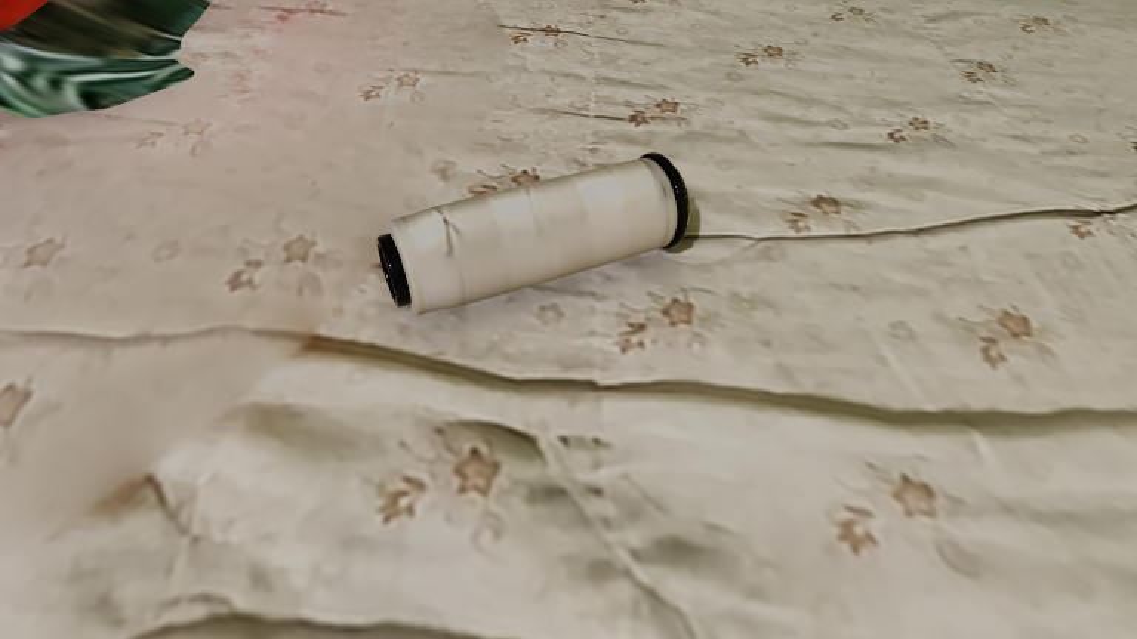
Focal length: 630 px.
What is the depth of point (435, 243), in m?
0.224
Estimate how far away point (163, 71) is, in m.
0.350
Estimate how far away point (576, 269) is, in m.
0.253
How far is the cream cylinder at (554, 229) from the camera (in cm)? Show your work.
Real size ≈ 12.2 cm
Endpoints: (383, 272), (688, 196)
Size in the image = √((688 - 383)² + (272 - 196)²) = 314 px
Depth = focal length · real size / size in the image = 630 · 12.2 / 314 = 24.5 cm
